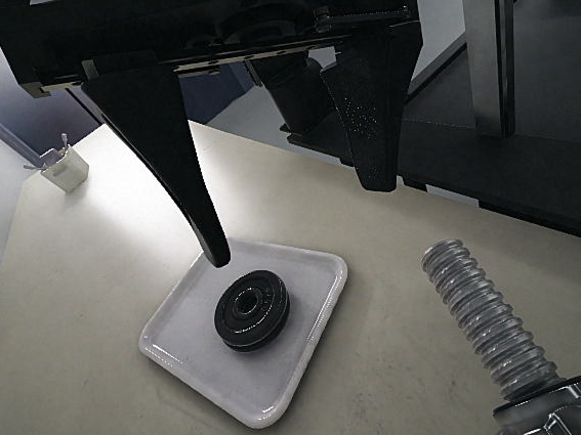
How wide is the black weight plate at 244,328 where the fingers would close on it?
~9.1 centimetres
